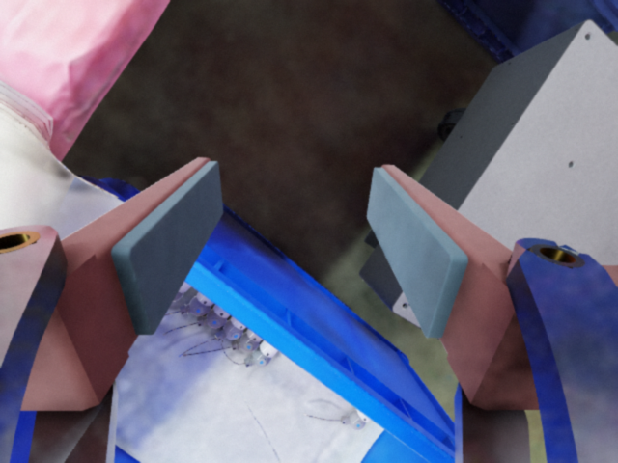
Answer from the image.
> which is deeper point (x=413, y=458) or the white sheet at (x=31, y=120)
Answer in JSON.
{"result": "point (x=413, y=458)"}
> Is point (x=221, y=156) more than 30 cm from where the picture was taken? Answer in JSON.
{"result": true}
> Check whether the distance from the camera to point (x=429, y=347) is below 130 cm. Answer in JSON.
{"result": true}
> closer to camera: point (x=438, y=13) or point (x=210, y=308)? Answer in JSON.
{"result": "point (x=210, y=308)"}
